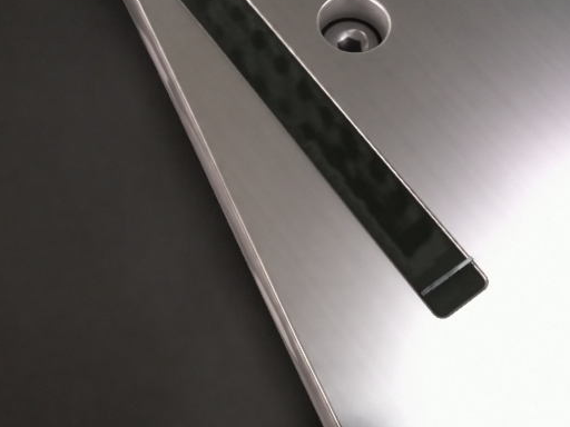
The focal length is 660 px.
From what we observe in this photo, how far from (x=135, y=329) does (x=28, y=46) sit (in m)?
0.08

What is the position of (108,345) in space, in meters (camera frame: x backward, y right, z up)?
(-0.131, -0.036, -0.027)

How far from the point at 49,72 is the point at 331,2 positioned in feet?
0.22

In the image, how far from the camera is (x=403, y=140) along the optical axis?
0.13 metres

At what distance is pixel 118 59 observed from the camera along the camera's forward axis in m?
0.16

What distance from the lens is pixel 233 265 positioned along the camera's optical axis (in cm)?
13.9

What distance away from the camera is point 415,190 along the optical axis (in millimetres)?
124

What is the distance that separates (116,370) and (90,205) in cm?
3.7

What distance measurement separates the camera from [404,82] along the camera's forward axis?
134 mm

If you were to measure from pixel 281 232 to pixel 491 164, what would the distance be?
0.04m

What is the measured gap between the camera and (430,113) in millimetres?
131

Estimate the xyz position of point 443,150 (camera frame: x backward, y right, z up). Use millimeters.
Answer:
(-128, 31, 12)

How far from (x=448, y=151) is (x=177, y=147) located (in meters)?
0.06

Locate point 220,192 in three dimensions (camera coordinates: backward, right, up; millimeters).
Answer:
(-133, -13, 4)

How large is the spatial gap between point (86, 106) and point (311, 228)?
0.07 m

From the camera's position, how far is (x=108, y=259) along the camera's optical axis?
0.14 m

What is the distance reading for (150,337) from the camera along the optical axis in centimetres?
13.2

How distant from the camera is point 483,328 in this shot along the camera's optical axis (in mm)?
114
